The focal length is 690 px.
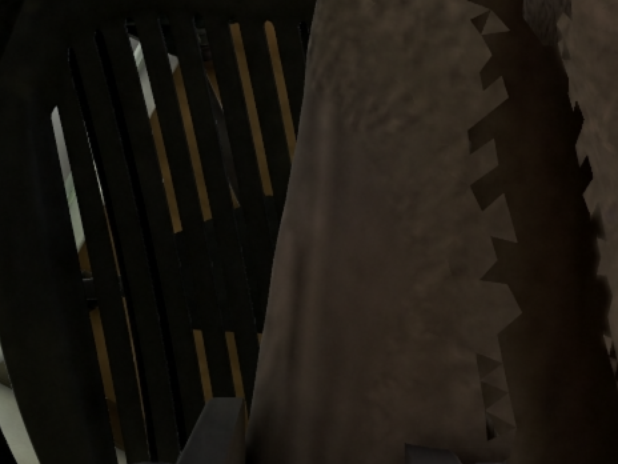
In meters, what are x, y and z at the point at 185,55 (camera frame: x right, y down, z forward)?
(-0.093, -0.132, 0.527)

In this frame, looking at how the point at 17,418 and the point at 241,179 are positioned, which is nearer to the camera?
the point at 241,179

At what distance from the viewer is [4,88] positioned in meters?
0.516

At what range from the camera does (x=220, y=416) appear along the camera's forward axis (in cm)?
10.1

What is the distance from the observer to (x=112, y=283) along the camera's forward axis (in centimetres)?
56.4

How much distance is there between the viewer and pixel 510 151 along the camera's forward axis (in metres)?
0.122

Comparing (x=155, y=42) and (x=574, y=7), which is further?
(x=155, y=42)

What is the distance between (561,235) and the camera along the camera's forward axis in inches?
5.13

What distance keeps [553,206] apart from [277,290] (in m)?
0.053

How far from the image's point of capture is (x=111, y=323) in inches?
22.15

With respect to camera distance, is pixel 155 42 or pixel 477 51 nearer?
pixel 477 51

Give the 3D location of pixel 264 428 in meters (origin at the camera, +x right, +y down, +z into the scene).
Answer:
(-0.007, 0.032, 0.112)

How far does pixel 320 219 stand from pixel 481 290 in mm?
30

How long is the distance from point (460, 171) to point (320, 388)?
0.038 m

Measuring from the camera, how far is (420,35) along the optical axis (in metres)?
0.099

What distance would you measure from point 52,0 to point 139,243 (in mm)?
190

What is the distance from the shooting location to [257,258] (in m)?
0.554
